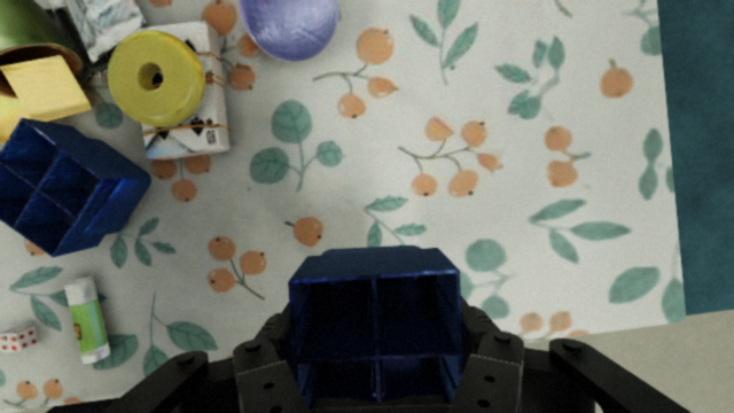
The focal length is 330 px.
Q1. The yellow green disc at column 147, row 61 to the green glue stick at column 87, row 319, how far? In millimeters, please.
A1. About 206 mm.

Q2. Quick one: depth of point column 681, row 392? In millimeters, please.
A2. About 1038 mm.

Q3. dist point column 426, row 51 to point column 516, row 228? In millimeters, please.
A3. About 158 mm.

